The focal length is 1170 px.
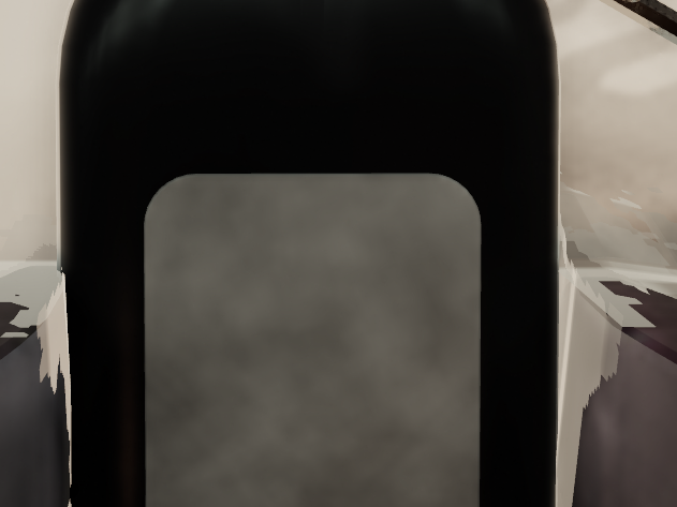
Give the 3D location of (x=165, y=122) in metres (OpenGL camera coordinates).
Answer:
(-0.012, 0.009, -0.079)

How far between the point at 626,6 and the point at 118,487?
0.165 ft

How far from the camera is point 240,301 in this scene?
0.080 metres

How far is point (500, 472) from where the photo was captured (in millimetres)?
83

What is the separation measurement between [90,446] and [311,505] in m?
0.016

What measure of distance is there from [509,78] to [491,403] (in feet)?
0.074

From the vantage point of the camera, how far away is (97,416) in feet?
0.266

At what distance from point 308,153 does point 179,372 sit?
0.017 meters

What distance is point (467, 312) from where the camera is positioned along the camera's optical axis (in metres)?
0.081

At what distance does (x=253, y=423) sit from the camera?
81 millimetres

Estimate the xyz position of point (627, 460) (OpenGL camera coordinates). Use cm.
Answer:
(1.7, -1.2, -7.2)

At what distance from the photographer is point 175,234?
0.260 ft

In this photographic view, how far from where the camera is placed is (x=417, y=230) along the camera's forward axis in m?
0.081

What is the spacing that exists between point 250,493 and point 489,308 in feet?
0.068

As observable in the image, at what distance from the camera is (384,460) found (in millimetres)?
81

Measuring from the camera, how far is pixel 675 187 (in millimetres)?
124

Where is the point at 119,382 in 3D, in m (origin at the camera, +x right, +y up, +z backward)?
(-0.015, -0.009, -0.081)
